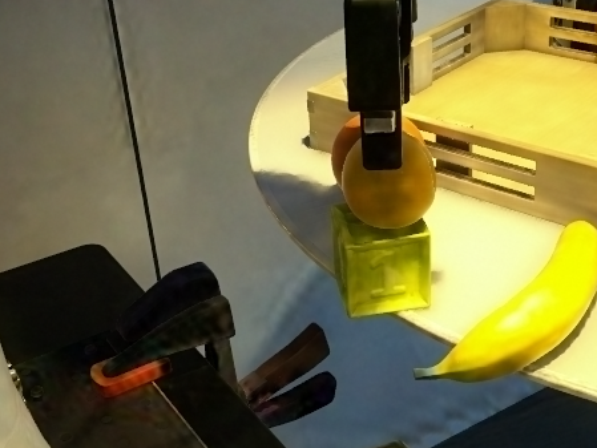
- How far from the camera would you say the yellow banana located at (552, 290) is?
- 543 millimetres
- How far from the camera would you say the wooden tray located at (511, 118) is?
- 836 millimetres
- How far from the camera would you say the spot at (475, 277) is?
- 635 millimetres
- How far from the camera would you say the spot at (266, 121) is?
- 886 millimetres
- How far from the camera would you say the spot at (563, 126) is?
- 814 millimetres
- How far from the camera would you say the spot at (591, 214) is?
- 662 millimetres
